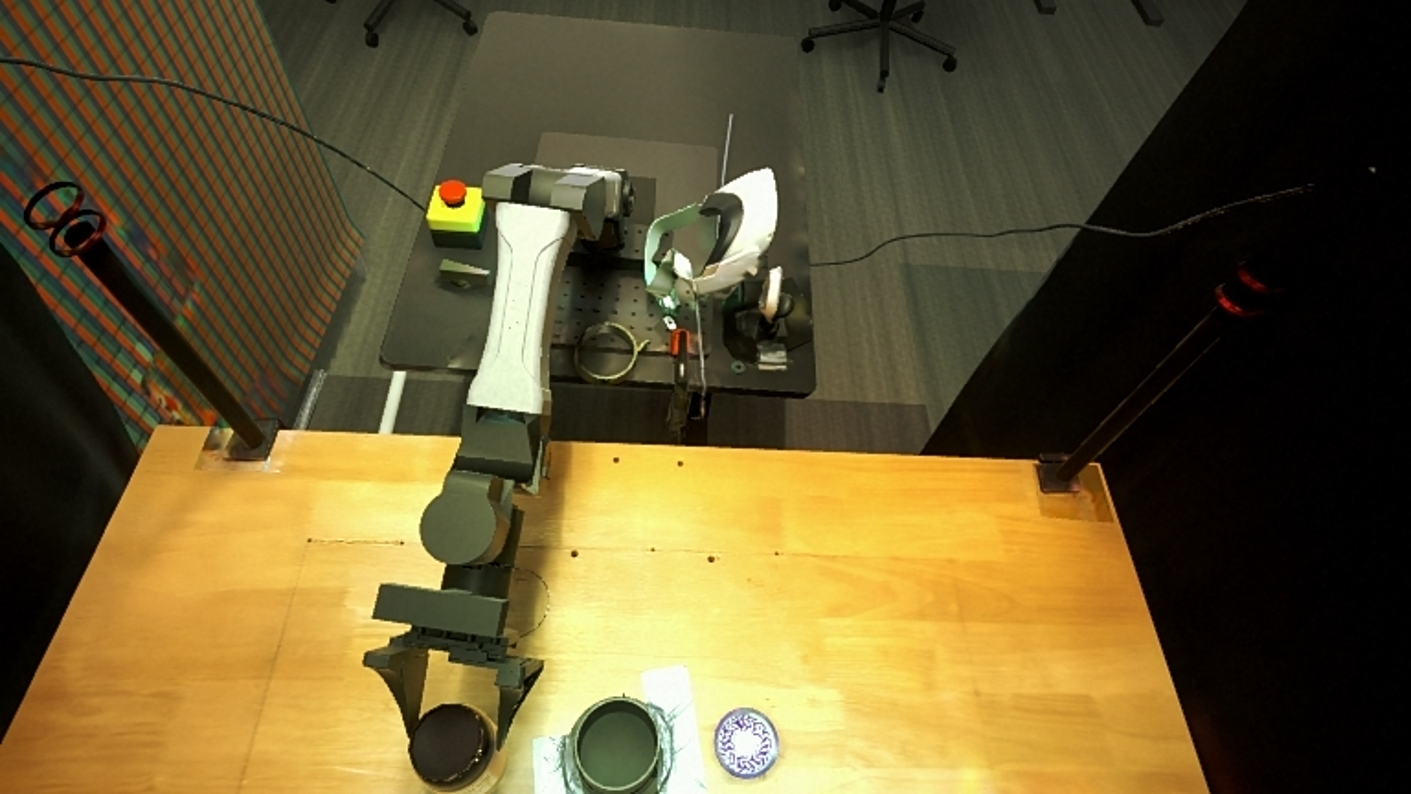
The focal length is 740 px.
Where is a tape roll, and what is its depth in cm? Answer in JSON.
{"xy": [605, 381], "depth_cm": 99.8}
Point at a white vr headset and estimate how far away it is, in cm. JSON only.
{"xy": [750, 241], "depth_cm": 89.0}
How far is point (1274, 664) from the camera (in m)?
0.74
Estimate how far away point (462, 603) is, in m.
0.54
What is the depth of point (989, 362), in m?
1.25
